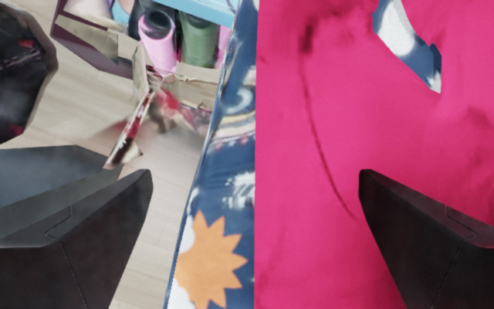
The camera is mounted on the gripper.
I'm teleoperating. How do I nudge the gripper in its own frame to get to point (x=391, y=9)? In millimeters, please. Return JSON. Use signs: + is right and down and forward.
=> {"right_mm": 60, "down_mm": -64, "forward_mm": 38}
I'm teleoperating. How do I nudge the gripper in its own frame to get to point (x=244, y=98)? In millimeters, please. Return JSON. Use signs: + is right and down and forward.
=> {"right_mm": -4, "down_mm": -32, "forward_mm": 12}
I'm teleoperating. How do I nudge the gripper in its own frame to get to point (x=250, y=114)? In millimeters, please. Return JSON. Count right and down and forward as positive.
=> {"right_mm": -2, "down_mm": -25, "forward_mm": 10}
